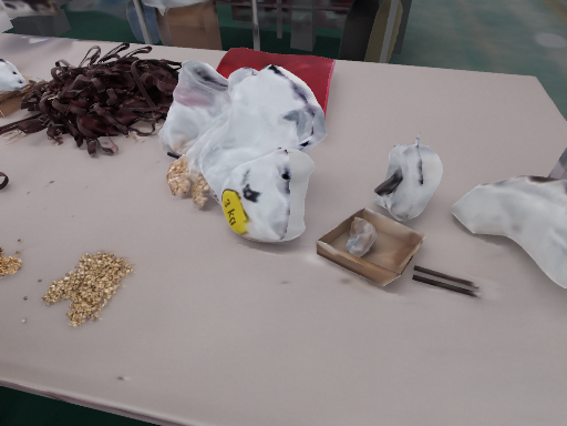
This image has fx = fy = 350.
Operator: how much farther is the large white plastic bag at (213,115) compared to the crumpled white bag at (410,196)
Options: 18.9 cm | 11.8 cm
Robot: 18.9 cm
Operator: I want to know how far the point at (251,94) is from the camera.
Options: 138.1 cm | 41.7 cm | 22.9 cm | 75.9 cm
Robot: 75.9 cm
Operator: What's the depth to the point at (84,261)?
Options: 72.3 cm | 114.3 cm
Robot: 72.3 cm
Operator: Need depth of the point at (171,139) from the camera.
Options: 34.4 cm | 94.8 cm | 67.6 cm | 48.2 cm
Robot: 94.8 cm
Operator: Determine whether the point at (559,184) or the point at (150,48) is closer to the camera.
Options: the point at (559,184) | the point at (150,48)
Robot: the point at (559,184)
